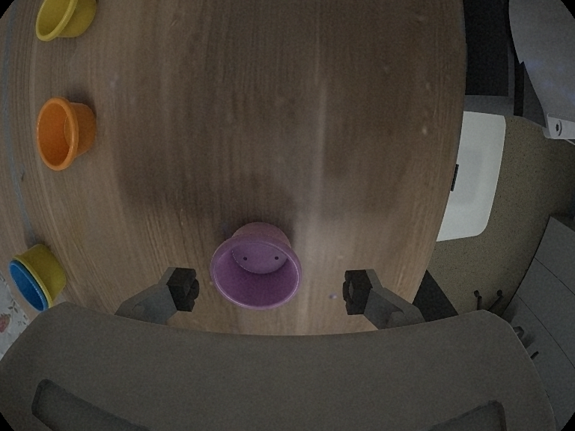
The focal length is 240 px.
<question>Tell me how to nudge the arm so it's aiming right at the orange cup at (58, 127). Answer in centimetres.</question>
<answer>18.3 cm to the left, 9.6 cm up</answer>
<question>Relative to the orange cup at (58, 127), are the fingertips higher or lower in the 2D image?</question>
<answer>lower</answer>
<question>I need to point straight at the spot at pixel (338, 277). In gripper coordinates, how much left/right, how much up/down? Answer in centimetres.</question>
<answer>5.2 cm to the right, 4.6 cm down</answer>
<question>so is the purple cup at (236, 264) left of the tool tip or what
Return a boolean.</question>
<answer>true</answer>
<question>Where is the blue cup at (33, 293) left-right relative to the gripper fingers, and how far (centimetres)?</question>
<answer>32.5 cm to the left</answer>
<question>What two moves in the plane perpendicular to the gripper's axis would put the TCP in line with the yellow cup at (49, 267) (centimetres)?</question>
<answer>27.0 cm to the left, 4.8 cm down</answer>
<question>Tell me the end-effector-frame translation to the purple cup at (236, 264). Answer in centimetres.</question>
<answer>3.0 cm to the left, 2.9 cm down, 5.2 cm forward</answer>
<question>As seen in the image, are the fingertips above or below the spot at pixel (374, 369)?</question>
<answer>above</answer>
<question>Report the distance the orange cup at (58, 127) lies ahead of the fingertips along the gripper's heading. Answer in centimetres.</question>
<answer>4.8 cm</answer>
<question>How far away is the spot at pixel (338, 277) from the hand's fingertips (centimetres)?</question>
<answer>8.9 cm</answer>
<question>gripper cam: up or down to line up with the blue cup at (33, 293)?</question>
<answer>down</answer>
